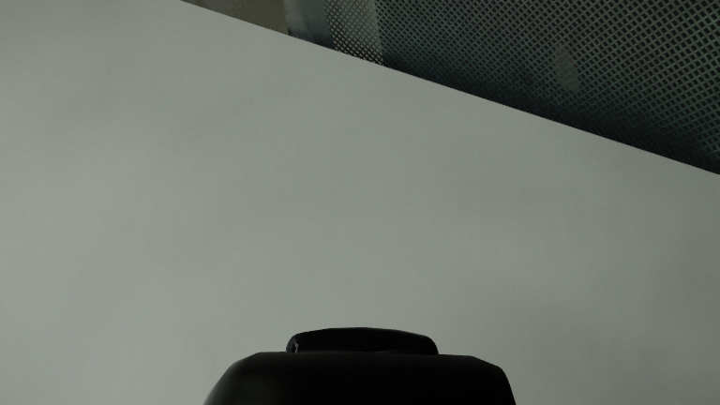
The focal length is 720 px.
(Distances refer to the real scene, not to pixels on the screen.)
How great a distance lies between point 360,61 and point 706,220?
27.3cm

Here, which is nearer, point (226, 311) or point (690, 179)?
point (690, 179)

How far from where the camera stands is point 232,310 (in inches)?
17.77

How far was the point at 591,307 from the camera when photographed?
355 mm

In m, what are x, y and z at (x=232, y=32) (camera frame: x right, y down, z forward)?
(-0.112, -0.149, 0.632)

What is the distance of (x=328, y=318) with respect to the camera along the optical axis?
417 mm

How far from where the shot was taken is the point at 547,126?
16.89 inches

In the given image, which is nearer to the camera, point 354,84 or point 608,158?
point 608,158

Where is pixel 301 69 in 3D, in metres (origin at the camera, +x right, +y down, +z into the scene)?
(-0.046, -0.103, 0.560)

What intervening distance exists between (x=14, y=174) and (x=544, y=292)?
49.9cm

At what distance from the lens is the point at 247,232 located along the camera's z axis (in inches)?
19.06

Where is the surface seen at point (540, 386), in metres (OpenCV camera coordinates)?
(0.086, 0.088, 0.344)

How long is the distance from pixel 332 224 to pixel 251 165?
98 mm

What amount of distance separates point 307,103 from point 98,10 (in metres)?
0.36

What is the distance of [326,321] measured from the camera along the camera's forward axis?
16.41 inches

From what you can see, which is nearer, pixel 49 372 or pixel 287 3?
pixel 49 372

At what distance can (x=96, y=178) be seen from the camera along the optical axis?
594 millimetres

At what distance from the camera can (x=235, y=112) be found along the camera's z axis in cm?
56.5

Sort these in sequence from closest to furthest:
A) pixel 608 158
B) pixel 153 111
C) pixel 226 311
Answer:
pixel 608 158 → pixel 226 311 → pixel 153 111

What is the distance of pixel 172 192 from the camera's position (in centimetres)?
54.2

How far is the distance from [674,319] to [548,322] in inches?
2.28

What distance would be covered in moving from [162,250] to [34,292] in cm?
11.7

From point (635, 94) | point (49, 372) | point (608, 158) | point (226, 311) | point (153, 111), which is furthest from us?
point (153, 111)
